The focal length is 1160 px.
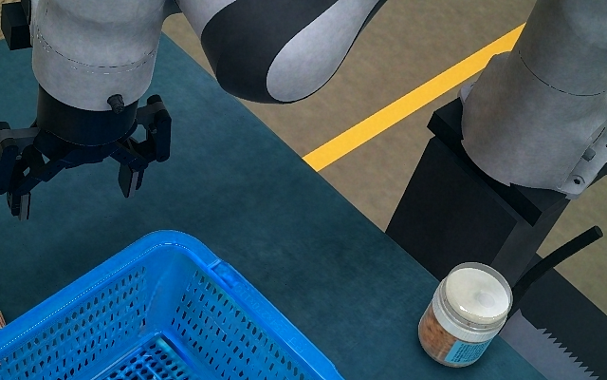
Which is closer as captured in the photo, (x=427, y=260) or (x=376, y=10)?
(x=376, y=10)

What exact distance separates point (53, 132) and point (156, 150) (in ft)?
0.36

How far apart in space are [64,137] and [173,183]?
0.34 m

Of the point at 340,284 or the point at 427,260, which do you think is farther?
the point at 427,260

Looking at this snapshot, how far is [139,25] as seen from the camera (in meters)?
0.78

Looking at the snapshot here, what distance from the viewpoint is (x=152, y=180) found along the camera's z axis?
1198 millimetres

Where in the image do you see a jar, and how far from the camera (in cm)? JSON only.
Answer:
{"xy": [460, 351], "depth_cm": 110.9}

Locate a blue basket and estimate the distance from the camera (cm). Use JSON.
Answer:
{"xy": [174, 269], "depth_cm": 104.1}

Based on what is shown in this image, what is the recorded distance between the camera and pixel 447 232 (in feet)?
4.54

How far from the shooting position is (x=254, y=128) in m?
1.28

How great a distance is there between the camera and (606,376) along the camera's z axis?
74.04 inches

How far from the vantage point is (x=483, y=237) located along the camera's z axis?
1.34 meters

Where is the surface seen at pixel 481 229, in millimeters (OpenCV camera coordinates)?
(205, 45, 1336)

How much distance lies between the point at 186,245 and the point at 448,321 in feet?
0.85

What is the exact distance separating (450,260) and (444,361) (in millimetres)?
287

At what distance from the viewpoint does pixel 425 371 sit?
113.1cm

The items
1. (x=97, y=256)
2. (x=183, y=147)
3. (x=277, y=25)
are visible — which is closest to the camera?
(x=277, y=25)

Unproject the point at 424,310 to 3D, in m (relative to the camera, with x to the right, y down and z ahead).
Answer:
(0.123, 0.122, 1.177)

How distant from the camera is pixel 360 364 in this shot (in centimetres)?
111.9
